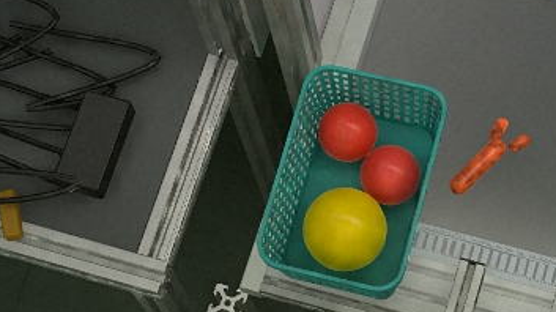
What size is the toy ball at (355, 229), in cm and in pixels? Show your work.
Physical size ≈ 9.6 cm
Opposite edges: (302, 229), (387, 229)
Size in the image = 387 - 302 = 85 px
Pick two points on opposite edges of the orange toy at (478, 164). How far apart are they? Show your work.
Physical size ≈ 9.6 cm
Opposite edges: (456, 193), (504, 132)
Size in the image = √((504 - 456)² + (193 - 132)²) = 78 px
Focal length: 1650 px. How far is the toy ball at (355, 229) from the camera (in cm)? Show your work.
Depth = focal length × physical size / size in the image = 1650 × 9.6 / 85 = 186.4 cm
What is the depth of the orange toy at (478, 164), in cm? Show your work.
Depth = focal length × physical size / size in the image = 1650 × 9.6 / 78 = 203.1 cm
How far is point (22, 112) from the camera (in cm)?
201.7
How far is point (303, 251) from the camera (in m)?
1.92
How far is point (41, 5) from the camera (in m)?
2.02
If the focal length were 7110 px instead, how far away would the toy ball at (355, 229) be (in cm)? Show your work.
Depth = focal length × physical size / size in the image = 7110 × 9.6 / 85 = 803.0 cm
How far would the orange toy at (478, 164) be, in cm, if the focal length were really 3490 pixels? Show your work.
Depth = focal length × physical size / size in the image = 3490 × 9.6 / 78 = 429.5 cm
